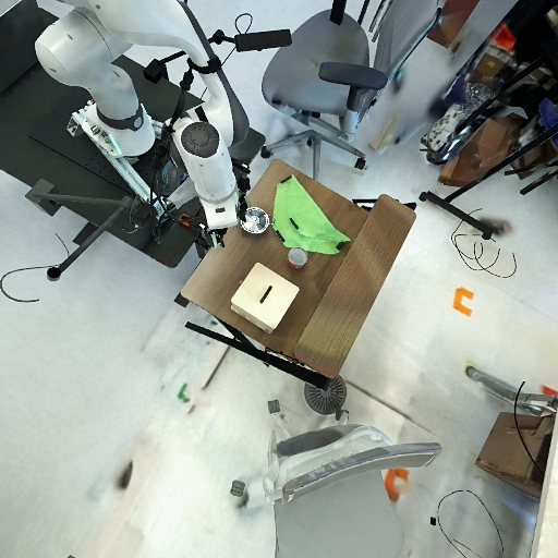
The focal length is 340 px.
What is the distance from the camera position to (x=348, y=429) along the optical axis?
50.55 inches

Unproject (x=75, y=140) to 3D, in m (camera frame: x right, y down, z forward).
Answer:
(-0.676, -0.462, 1.117)

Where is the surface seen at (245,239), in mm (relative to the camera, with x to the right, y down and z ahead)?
(-115, -137, 1161)

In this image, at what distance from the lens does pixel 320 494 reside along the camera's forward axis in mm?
1185

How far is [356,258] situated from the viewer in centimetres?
105.7

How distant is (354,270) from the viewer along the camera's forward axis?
3.425 feet

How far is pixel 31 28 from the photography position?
42.84 inches

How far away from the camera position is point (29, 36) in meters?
1.102

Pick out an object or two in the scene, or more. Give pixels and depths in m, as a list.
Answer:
- wooden box (276, 296): 1.006 m
- green cloth (317, 233): 1.196 m

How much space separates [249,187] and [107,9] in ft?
2.525

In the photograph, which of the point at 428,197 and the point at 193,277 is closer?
the point at 193,277

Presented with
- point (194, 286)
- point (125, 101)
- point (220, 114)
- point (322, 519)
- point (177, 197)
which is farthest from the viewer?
point (322, 519)

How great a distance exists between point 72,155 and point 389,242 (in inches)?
42.32

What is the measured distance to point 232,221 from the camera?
71.3cm

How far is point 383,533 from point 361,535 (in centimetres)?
8.1

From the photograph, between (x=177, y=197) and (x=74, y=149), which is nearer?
(x=177, y=197)

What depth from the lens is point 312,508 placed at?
3.837ft

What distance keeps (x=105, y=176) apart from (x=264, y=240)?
0.559 m
